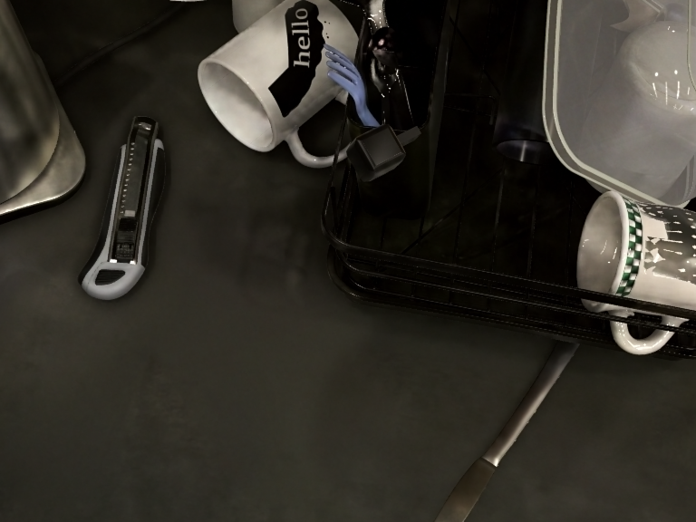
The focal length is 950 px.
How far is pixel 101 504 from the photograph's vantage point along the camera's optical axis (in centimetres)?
63.0

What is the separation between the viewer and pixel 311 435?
66.3 centimetres

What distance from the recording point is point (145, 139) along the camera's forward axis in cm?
75.8

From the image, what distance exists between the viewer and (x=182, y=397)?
0.670 m

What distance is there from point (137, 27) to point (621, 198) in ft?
1.477

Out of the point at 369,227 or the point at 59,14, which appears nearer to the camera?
the point at 369,227

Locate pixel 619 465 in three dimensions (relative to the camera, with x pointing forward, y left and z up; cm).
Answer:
(66.7, -19.3, -14.5)

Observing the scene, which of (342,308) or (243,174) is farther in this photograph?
(243,174)

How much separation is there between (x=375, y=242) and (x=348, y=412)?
5.29 inches

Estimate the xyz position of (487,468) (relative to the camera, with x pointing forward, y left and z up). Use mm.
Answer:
(658, -97, -145)

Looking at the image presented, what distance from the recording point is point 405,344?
701 mm

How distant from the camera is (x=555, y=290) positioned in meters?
0.595

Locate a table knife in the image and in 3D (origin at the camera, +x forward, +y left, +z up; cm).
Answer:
[449,513], at (64.1, -6.9, -17.2)

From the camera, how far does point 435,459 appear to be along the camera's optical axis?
66.0 centimetres

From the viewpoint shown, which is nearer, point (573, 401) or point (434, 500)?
point (434, 500)

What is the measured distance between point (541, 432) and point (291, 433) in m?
0.179

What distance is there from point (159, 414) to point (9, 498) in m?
0.110

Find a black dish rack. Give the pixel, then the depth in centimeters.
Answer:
(491,275), 59.3 centimeters

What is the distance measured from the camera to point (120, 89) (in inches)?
31.39
